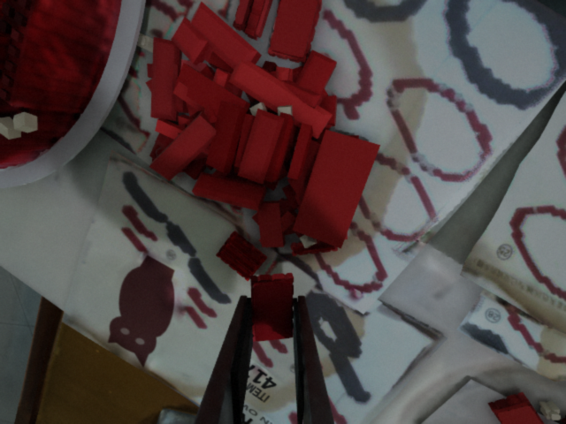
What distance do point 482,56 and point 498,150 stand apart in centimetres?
5.2

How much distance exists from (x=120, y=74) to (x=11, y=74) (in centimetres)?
5.1

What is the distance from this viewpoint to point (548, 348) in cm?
16.4

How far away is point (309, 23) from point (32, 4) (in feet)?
0.450

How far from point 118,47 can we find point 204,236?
0.136 meters

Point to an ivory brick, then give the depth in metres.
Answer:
(552, 411), 0.179 metres

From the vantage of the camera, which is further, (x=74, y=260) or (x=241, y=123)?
(x=74, y=260)

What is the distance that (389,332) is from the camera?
19.5cm

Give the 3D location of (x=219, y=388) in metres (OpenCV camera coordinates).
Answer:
(-0.023, 0.064, 0.096)

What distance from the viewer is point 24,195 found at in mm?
245

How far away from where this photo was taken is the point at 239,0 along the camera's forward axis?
16.1cm

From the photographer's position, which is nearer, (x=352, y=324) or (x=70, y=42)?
(x=70, y=42)

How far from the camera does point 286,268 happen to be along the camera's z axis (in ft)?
0.658

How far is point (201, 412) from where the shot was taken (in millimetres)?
87

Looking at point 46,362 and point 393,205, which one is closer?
point 393,205

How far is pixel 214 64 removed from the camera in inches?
6.46

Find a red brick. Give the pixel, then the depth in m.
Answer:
[278, 299], 0.147 m

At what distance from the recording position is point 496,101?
0.145 metres

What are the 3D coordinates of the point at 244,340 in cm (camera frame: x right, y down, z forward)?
(-1.8, 5.9, 12.1)
